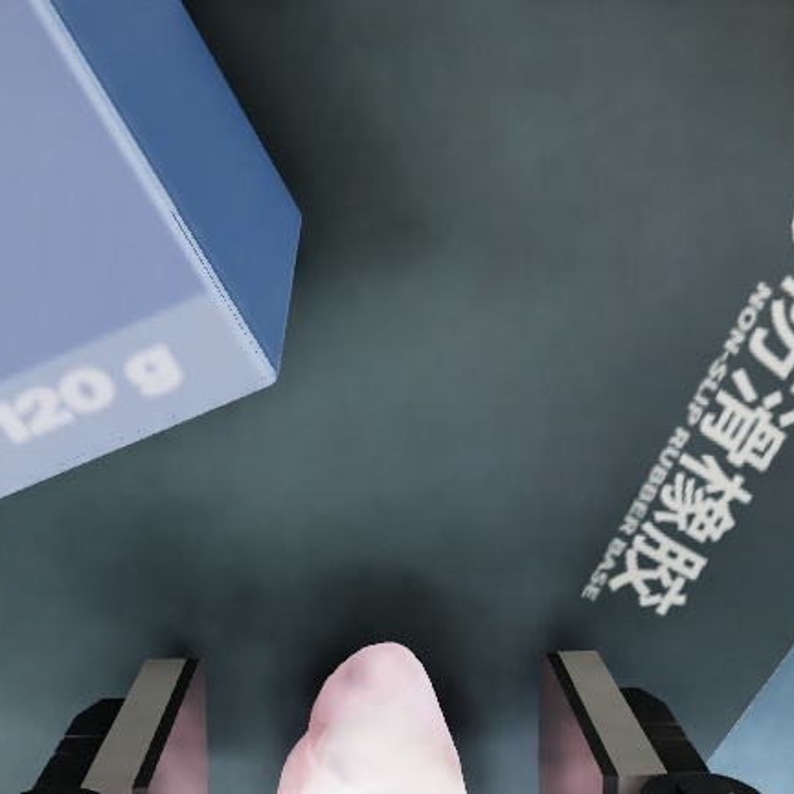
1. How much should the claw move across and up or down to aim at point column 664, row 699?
right 0.040 metres and up 0.000 metres
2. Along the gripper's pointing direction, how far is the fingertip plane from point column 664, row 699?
0.010 metres
